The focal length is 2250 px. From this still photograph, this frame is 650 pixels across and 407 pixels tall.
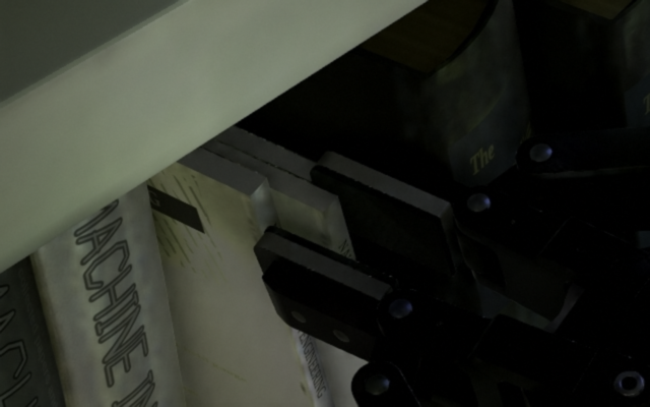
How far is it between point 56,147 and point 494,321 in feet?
0.656

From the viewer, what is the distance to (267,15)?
325 mm

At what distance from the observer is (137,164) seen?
12.35 inches

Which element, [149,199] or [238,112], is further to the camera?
[149,199]

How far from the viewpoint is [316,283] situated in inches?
20.10

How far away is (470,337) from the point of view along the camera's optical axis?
486 millimetres

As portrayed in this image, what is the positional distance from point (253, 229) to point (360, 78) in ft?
0.156

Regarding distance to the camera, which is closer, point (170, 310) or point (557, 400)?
point (557, 400)

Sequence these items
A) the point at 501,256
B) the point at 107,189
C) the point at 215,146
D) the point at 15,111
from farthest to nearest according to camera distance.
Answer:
the point at 215,146
the point at 501,256
the point at 107,189
the point at 15,111

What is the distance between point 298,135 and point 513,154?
0.054m

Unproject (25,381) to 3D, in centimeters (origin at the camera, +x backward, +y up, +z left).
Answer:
(-52.4, -4.1, 7.0)

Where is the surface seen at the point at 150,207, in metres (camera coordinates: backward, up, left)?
(-0.556, -0.001, 0.043)

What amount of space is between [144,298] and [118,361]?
0.017 meters

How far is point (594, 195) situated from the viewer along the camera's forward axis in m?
0.526

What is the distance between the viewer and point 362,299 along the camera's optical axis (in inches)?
19.89

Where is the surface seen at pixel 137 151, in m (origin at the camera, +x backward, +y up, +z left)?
(-0.312, 0.007, 0.026)

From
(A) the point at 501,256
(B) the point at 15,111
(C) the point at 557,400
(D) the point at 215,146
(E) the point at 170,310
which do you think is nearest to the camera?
(B) the point at 15,111

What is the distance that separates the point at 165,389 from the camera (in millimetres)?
583

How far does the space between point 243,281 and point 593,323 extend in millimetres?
112

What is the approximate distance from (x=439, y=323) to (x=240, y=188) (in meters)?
0.068

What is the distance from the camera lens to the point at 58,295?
53.4 cm

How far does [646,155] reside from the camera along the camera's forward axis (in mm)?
504

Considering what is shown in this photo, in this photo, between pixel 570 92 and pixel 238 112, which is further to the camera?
pixel 570 92
